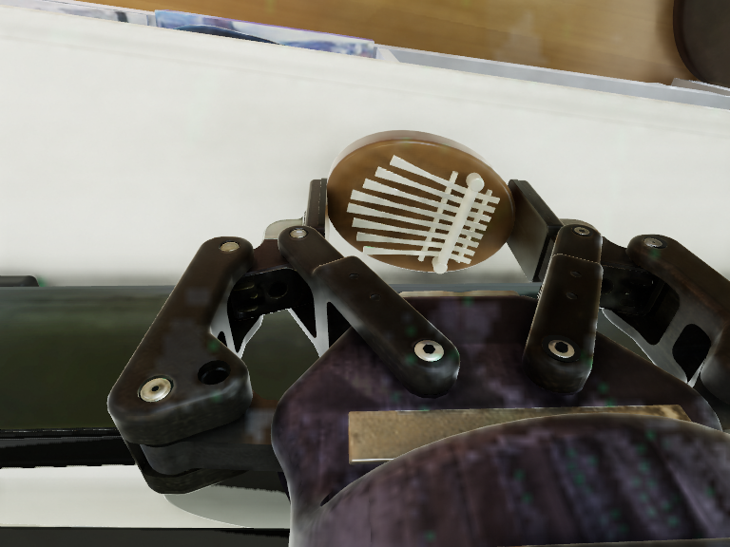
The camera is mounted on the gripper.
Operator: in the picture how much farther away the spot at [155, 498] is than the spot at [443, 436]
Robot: 10.1 inches
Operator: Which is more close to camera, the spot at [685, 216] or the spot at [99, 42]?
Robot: the spot at [99, 42]
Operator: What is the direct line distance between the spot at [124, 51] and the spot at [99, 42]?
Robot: 0.4 inches
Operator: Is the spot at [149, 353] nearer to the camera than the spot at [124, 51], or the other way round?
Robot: the spot at [149, 353]
